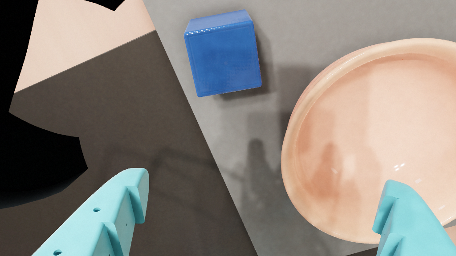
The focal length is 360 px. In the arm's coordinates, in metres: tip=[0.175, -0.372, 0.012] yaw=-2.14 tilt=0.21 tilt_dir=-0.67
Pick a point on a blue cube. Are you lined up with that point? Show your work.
Blue cube: at (234, 56)
Spot straight below the gripper: (218, 75)
Offset right in the image ≈ 0.007 m
Offset up in the image ≈ 0.008 m
Image right, in the arm's axes = (cos(yaw), sin(yaw)) = (cos(-2.14), sin(-2.14)) = (-0.539, -0.842)
Image up, in the arm's axes = (-sin(yaw), cos(yaw)) = (0.842, -0.539)
Move = offset right × image right + offset up × image up = 0.007 × (-0.539, -0.842) + 0.008 × (0.842, -0.539) = (0.003, -0.010) m
Target = tip + move = (0.175, -0.372) + (0.003, -0.010) = (0.178, -0.382) m
Distance to move = √(0.003² + (-0.010)²) = 0.010 m
Lined up (within 0.02 m)? 0.010 < 0.02, so yes
